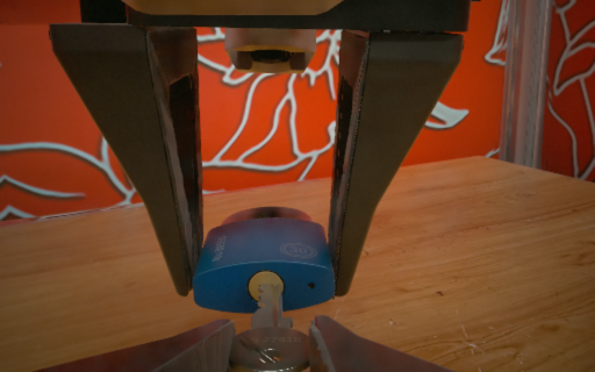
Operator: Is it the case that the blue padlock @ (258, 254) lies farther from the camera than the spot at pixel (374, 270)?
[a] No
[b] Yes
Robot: [a] No
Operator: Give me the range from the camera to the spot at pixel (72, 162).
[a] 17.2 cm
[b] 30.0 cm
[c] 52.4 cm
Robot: [c] 52.4 cm
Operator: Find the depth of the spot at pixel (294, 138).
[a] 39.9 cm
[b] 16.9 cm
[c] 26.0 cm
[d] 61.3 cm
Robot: [d] 61.3 cm
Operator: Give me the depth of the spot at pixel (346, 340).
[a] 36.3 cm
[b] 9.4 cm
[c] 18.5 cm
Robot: [b] 9.4 cm
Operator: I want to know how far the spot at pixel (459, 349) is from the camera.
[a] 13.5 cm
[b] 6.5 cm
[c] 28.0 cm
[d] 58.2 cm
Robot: [c] 28.0 cm
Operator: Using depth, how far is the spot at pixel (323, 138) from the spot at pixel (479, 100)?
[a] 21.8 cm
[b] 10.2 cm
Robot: [a] 21.8 cm
